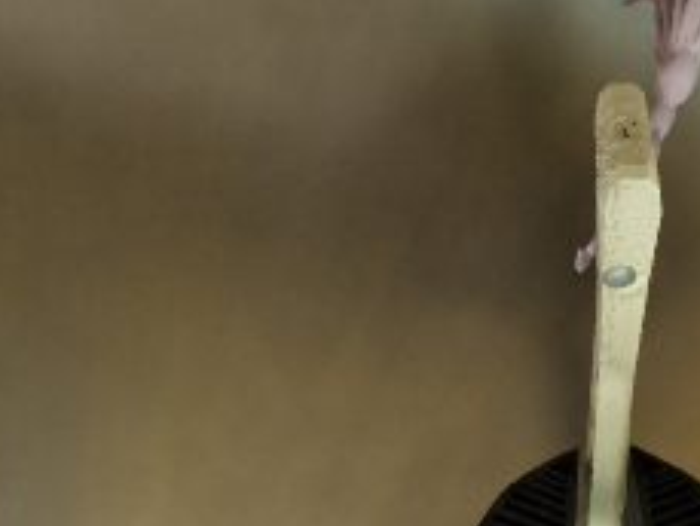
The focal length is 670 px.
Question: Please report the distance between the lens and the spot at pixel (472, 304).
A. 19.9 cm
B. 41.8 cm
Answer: A

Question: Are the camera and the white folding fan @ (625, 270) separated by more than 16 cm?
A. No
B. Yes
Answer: A

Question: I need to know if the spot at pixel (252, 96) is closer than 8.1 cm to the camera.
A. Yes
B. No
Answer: B

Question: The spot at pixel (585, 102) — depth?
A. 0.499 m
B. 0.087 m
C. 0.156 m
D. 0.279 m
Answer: C

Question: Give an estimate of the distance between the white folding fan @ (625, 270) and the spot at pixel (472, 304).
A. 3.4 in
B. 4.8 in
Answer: B

